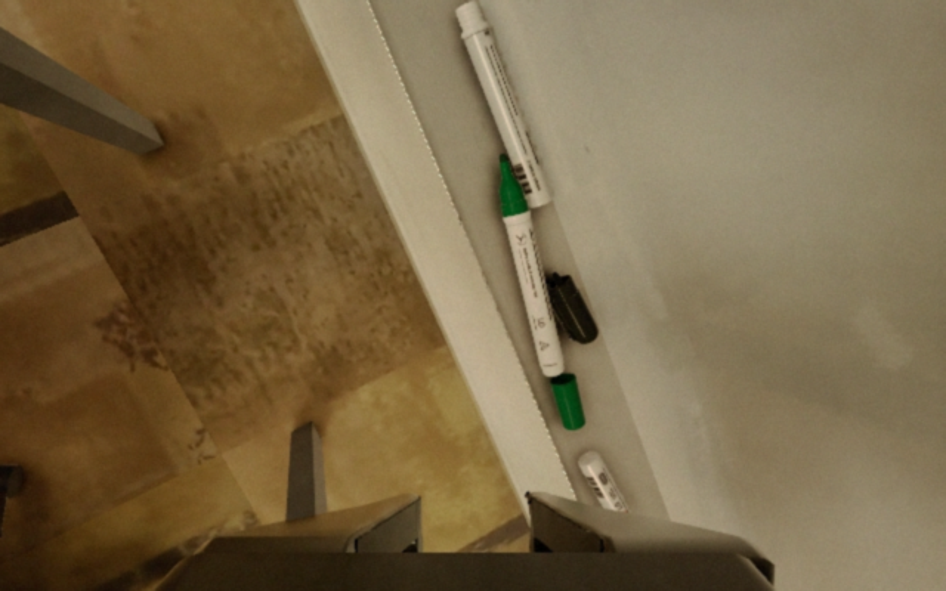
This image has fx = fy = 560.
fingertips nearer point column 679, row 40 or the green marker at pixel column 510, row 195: point column 679, row 40
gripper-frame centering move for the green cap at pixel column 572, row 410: 5.8 centimeters right, then 3.0 centimeters down
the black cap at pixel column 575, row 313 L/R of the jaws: right
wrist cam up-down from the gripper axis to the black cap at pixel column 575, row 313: 2.8 centimeters up
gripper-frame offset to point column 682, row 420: 10.9 centimeters right, then 2.5 centimeters down, then 15.2 centimeters forward
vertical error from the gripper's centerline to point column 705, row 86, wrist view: 11.7 centimeters up
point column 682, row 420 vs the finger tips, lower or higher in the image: higher
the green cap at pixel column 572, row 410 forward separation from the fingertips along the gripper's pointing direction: 18.9 centimeters
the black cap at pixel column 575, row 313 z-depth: 32.2 centimeters
